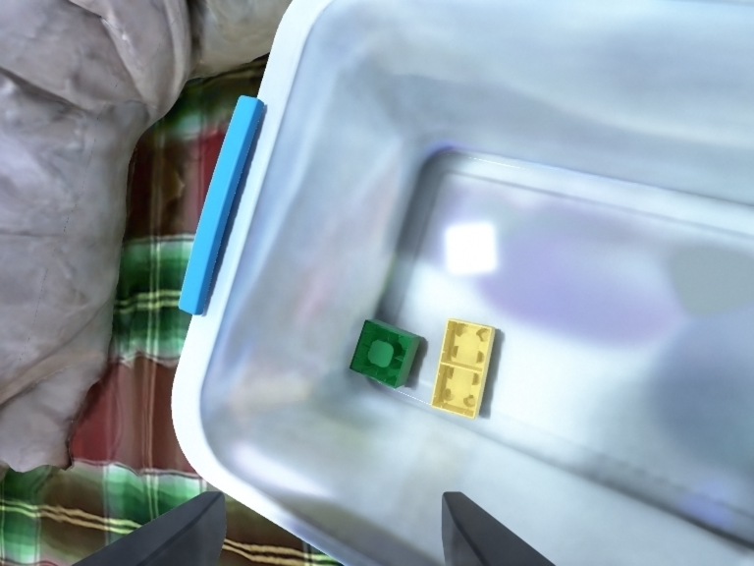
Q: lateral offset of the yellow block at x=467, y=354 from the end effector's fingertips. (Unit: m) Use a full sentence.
Measured sideways from the fingers, the position of the yellow block at x=467, y=354 is 0.055 m to the right.
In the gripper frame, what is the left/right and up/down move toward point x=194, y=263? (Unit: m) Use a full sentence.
The in-plane displacement between the gripper axis and point x=194, y=263 amounts to 0.049 m to the left and 0.051 m up.
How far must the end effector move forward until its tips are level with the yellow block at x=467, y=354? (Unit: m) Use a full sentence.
The forward distance from the fingertips along the gripper's pointing direction to the yellow block at x=467, y=354 is 0.136 m.
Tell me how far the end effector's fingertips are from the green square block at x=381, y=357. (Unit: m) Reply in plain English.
Straight-line range from the fingertips to the green square block at x=381, y=357: 0.140 m.
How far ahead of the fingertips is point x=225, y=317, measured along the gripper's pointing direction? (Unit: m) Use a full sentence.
In the pointing direction, the distance still to close between the jaws and point x=225, y=317 is 0.057 m.
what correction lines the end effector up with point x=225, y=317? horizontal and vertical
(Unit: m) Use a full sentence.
In the wrist camera view, aligning the jaws with point x=225, y=317 takes a move of 0.041 m to the left and 0.033 m up.
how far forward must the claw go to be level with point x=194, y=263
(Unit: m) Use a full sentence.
For the fingertips to be even with point x=194, y=263, the arm must advance 0.055 m.
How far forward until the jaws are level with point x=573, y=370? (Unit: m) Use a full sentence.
In the pointing direction, the distance still to close between the jaws and point x=573, y=370 is 0.125 m.
